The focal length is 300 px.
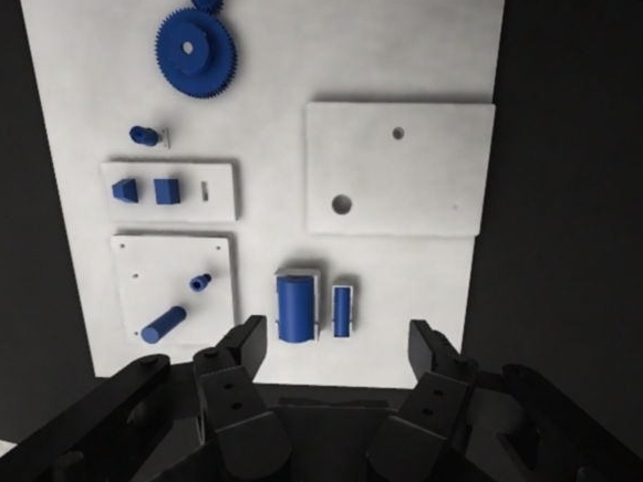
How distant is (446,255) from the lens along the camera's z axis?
0.269m

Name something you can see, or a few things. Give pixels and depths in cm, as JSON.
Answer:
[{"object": "blue peg", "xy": [153, 332], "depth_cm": 25.8}, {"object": "large blue cylinder", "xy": [299, 318], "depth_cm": 26.1}, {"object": "thin blue rod", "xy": [340, 304], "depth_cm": 27.4}, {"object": "blue disc", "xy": [187, 70], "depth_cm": 24.2}]

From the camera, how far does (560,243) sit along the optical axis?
0.263 m

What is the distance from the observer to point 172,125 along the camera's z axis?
27.2 cm

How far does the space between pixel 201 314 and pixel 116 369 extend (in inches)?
4.93

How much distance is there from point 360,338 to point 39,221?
1.096 feet

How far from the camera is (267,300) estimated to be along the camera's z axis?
0.971ft

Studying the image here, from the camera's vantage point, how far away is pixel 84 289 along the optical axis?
0.313m

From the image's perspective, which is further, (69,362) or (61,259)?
(69,362)

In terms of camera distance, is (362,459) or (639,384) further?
(639,384)

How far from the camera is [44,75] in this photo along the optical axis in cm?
27.5

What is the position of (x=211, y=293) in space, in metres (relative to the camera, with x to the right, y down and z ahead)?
(-0.103, 0.051, 0.292)

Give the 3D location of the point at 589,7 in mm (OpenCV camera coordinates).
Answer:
(211, -183, 226)

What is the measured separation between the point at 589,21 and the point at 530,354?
296mm

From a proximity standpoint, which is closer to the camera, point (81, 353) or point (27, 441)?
point (27, 441)

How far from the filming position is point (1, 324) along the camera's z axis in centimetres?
33.9

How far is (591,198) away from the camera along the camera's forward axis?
0.828ft

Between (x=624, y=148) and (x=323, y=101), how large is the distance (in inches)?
10.31
